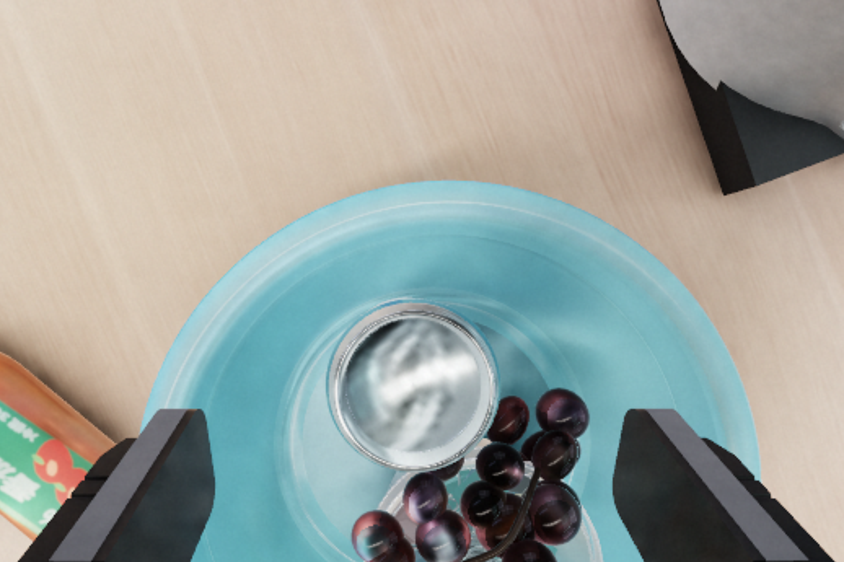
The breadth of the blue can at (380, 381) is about 4.9 cm.
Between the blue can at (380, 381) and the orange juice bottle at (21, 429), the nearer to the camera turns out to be the blue can.
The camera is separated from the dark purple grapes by 19.6 cm.
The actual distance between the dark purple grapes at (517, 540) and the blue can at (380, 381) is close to 7.8 cm.
